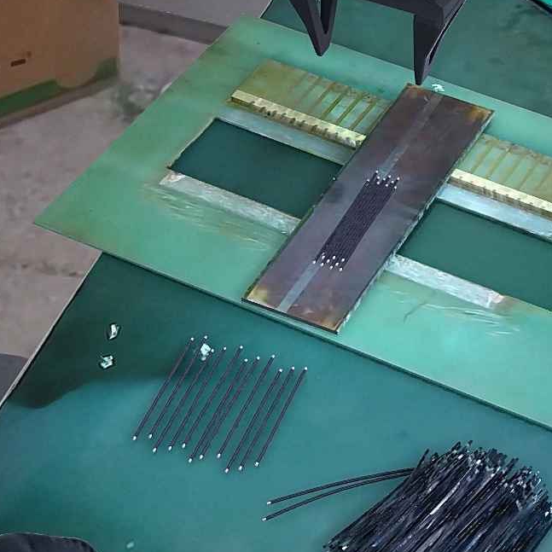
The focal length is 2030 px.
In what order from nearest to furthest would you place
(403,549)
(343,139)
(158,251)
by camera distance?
(403,549), (158,251), (343,139)

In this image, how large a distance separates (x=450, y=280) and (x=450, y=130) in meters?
0.155

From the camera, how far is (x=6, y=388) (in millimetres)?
2044

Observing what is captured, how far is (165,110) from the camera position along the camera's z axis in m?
1.487

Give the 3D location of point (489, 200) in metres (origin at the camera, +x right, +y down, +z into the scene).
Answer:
(0.149, -0.053, 1.423)

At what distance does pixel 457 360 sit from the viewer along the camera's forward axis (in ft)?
4.261

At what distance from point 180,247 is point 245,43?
24.8 centimetres

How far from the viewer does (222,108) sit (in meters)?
1.492

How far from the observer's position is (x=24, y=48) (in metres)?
2.653

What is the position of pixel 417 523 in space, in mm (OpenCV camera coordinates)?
(82, 144, 1181)

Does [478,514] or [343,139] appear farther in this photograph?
[343,139]

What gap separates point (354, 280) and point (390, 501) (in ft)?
0.642

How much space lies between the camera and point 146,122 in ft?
4.840

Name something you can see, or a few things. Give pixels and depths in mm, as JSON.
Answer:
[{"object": "brown flat plate", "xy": [420, 129], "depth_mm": 1467}]

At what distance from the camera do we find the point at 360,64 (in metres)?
1.542

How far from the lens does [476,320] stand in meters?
1.328

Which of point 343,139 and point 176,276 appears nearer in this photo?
point 176,276

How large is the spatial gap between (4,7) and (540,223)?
1337 mm
